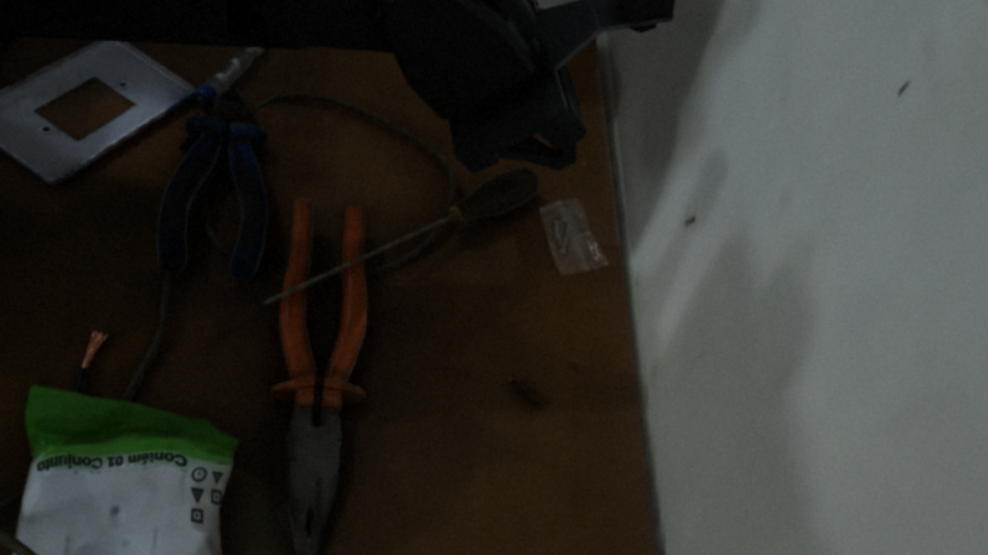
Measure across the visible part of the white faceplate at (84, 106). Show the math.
Physical span: about 12.1 cm
Opposite edges: (2, 150), (164, 65)
Apparent span = sqrt((164 - 2)^2 + (150 - 65)^2) = 183 px
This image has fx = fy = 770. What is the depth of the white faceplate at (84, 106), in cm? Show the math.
Distance = focal length * physical span / apparent span = 770 * 12.1 / 183 = 50.9 cm
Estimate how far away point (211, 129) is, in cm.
49.7
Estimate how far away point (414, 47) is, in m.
0.355
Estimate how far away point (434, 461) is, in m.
0.430
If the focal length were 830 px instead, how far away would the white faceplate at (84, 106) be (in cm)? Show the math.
Distance = focal length * physical span / apparent span = 830 * 12.1 / 183 = 54.9 cm
